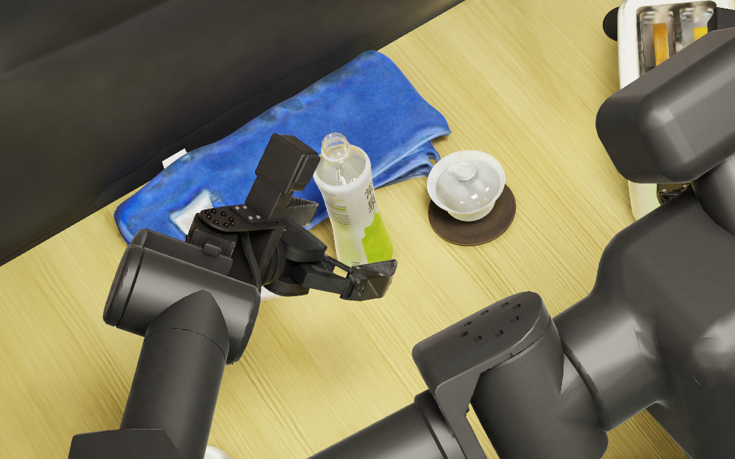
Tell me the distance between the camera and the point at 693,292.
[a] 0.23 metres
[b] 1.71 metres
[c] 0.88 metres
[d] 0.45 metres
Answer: b
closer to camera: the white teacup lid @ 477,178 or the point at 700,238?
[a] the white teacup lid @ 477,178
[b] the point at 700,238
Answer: b
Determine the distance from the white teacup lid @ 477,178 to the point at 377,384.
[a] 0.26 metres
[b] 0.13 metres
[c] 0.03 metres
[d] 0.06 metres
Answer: a
